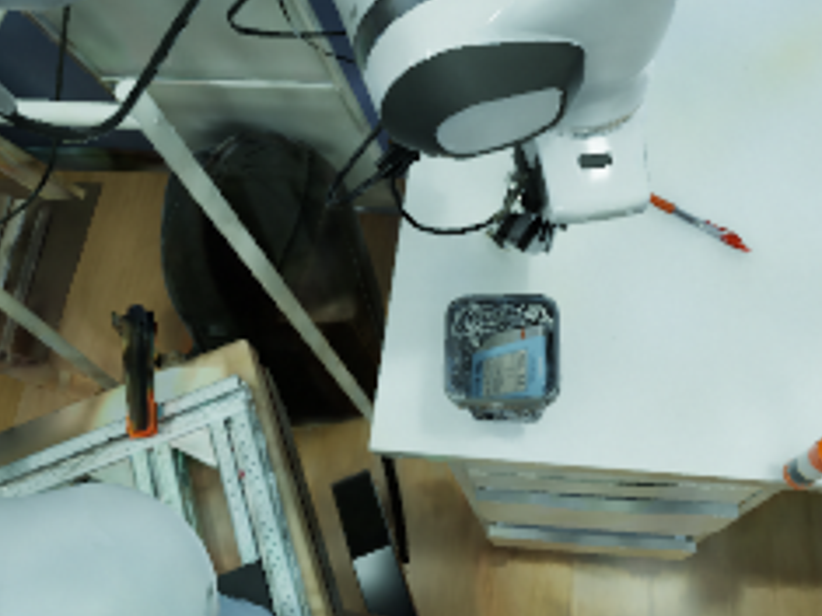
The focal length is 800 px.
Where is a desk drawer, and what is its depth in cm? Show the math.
Location: (589, 509)
Endpoints: (475, 502), (734, 518)
Apparent size = √((734 − 475)² + (518 − 502)²) = 259 px
Actual size ≈ 31.6 cm
Distance = focal length × actual size / apparent size = 800 × 31.6 / 259 = 97.6 cm
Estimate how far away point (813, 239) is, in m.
0.834
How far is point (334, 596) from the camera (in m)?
0.734
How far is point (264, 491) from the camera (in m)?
0.695
